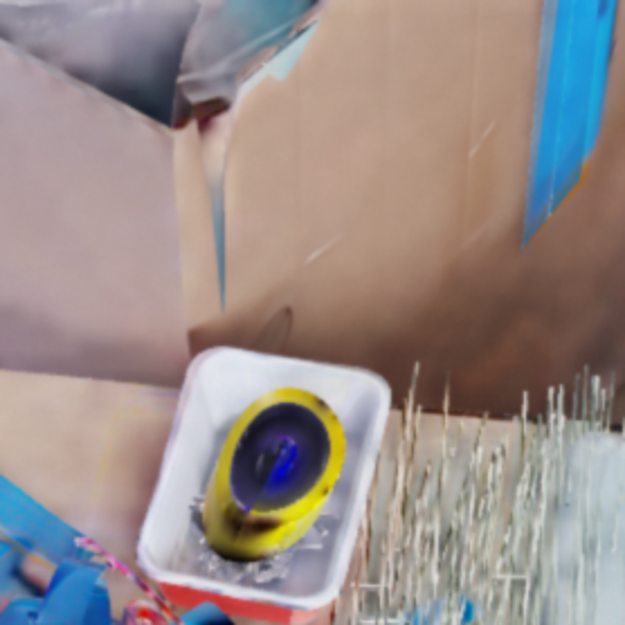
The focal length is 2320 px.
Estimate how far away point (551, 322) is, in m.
1.83
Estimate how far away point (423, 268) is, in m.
1.59
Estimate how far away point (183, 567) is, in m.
1.33
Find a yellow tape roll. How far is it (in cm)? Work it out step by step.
Position in the image: (275, 459)
Edge pixels: (231, 561), (314, 394)
Span in the image = √((314 − 231)² + (561 − 394)²) = 186 px
Actual span ≈ 11.1 cm
Distance = focal length × actual span / span in the image = 2320 × 11.1 / 186 = 138.5 cm
